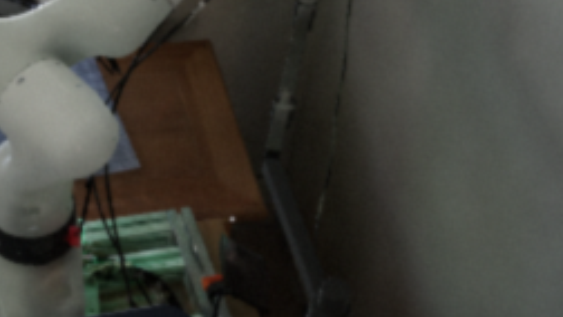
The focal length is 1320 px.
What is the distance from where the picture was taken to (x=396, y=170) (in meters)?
2.27

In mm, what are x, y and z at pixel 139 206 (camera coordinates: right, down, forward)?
(-227, 77, 2107)

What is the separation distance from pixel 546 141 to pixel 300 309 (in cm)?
116.6

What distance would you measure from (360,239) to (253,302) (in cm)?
66.1

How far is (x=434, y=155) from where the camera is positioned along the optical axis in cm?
210.5

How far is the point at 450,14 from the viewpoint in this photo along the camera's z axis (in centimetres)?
200.2

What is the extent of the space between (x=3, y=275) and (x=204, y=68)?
777 millimetres

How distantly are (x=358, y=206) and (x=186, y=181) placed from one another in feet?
1.42

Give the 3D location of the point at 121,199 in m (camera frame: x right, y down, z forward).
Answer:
(-0.257, 0.067, 2.111)

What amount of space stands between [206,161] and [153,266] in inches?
15.02

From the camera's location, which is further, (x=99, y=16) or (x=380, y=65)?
(x=380, y=65)

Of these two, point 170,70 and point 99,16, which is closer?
point 99,16

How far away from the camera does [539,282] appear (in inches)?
70.82

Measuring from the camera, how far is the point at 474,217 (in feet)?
6.50

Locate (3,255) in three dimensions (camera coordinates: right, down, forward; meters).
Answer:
(-0.357, 0.125, 1.678)

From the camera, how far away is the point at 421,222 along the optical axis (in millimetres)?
2182

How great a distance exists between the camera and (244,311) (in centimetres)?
186.9

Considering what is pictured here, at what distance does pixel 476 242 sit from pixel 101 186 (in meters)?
0.60

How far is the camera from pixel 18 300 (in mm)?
1675

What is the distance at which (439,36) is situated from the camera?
204.9 cm
